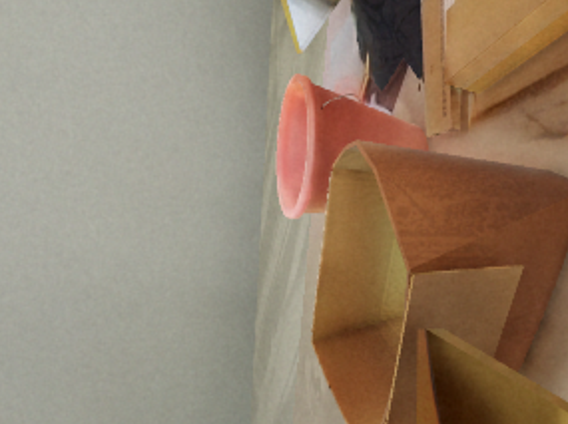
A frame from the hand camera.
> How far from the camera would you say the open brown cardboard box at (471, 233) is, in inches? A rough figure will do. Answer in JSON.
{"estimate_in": 13}
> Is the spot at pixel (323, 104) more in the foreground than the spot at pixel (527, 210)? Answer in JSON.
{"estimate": false}
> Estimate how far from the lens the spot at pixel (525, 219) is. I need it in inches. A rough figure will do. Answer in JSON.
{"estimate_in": 14}
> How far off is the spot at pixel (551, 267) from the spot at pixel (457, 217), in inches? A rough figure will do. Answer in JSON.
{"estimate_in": 8}
